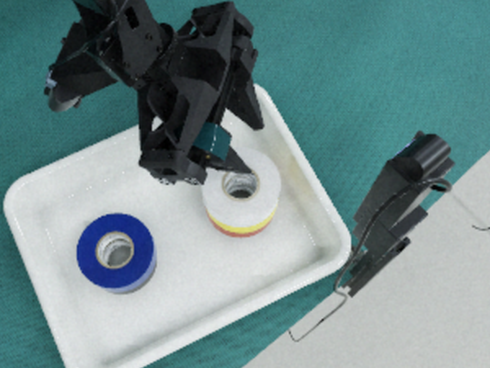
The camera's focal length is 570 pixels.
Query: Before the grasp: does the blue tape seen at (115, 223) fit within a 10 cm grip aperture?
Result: Yes.
